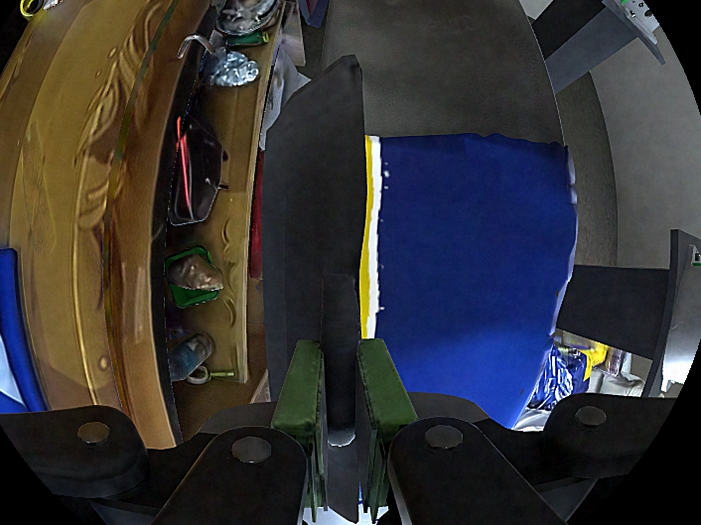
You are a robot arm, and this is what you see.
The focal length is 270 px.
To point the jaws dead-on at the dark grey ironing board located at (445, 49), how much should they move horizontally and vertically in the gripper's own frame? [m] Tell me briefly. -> Move the gripper 0.123 m right and 0.245 m up.
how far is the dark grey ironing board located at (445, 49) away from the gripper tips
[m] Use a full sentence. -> Measured from the fingertips, the dark grey ironing board is 0.313 m away.
